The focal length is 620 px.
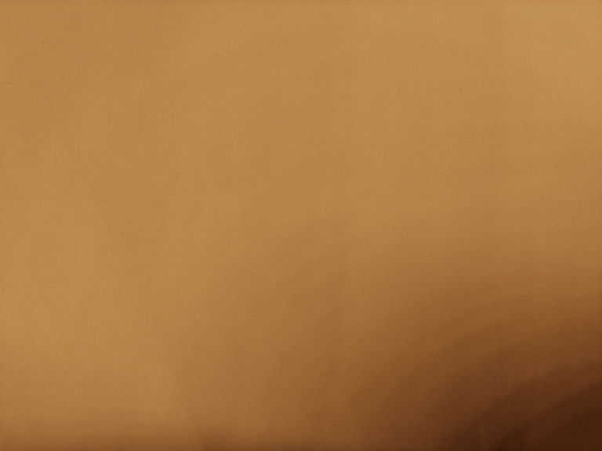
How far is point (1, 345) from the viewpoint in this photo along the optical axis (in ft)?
0.309

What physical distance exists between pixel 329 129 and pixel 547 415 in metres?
0.055

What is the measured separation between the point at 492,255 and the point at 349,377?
0.029m

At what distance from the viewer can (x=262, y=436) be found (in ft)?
0.309

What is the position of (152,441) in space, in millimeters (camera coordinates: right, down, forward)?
(-23, 33, 94)

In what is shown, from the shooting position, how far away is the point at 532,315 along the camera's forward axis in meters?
0.093

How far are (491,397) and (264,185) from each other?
47mm

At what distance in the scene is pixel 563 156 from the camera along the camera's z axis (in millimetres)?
93

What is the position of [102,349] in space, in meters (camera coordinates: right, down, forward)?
(-0.030, 0.019, 0.094)

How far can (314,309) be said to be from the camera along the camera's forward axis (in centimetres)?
9.4

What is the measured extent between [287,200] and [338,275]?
1.4 cm

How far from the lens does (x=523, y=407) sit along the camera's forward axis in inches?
3.69

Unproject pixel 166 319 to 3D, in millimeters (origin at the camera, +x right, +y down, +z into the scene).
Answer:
(-21, 14, 94)

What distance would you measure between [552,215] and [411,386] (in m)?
0.034

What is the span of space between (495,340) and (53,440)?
0.227ft

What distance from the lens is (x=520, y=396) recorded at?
9.4 cm

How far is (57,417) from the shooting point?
0.310ft

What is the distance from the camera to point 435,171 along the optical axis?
93 mm
